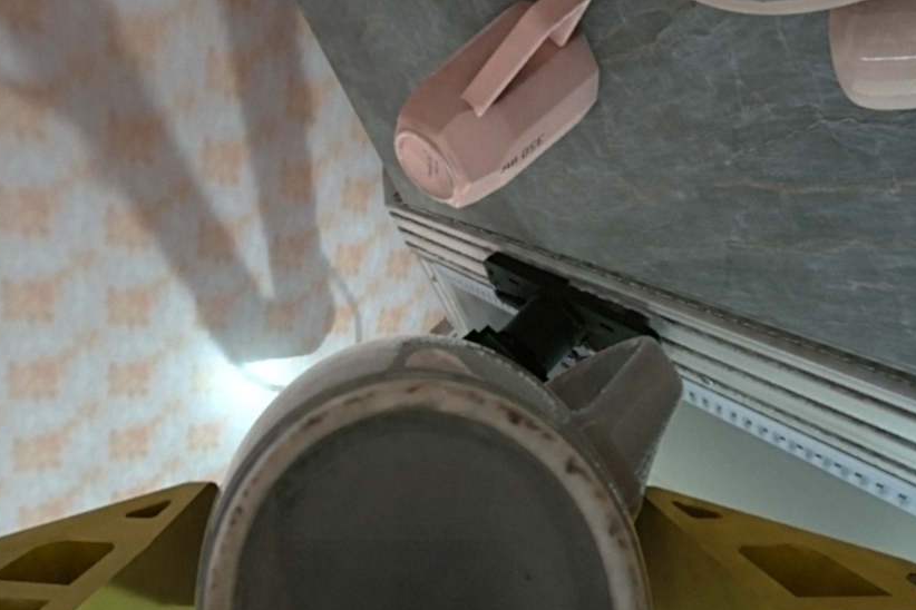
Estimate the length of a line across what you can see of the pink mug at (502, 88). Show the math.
Physical span ≈ 7.7 cm
Opposite edges: (465, 44), (550, 145)
Span in the image = √((550 - 465)² + (145 - 44)²) = 132 px
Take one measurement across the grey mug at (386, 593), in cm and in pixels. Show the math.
Physical span ≈ 5.3 cm
Opposite edges: (196, 592), (650, 596)
Span in the image = √((650 - 196)² + (596 - 592)²) = 454 px
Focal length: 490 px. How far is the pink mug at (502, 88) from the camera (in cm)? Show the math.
Distance = focal length · physical span / span in the image = 490 · 7.7 / 132 = 28.6 cm
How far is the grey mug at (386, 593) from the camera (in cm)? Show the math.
Distance = focal length · physical span / span in the image = 490 · 5.3 / 454 = 5.7 cm
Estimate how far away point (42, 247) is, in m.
0.49
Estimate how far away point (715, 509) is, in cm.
7.6
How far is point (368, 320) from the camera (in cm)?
77.1
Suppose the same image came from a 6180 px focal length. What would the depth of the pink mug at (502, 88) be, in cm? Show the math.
Distance = focal length · physical span / span in the image = 6180 · 7.7 / 132 = 360.5 cm
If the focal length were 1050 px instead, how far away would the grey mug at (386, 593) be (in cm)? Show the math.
Distance = focal length · physical span / span in the image = 1050 · 5.3 / 454 = 12.3 cm
